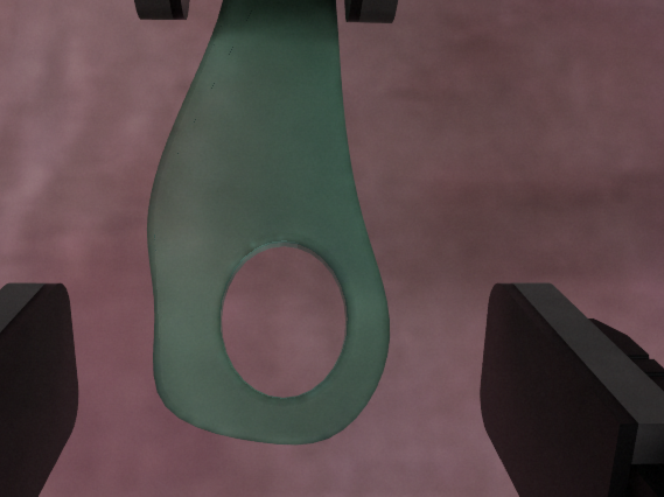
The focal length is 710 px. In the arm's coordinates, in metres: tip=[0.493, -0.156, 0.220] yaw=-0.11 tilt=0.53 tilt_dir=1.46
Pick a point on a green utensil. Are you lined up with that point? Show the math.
Green utensil: pixel (282, 170)
Spot straight below the gripper: (278, 380)
Error right in the picture ≈ 0.000 m
Error up in the picture ≈ 0.026 m
Picture right, in the arm's axes = (cos(yaw), sin(yaw)) = (cos(-0.11), sin(-0.11)) = (0.994, -0.110)
Picture up, in the arm's axes = (-sin(yaw), cos(yaw)) = (0.110, 0.994)
Move = error right · picture right + error up · picture up = 0.000 · (0.994, -0.110) + 0.026 · (0.110, 0.994) = (0.003, 0.026) m
New position = tip + move = (0.493, -0.156) + (0.003, 0.026) = (0.496, -0.130) m
Length of the move = √(0.003² + 0.026²) = 0.026 m
Lined up (within 0.02 m)? 0.026 ≥ 0.02, so no
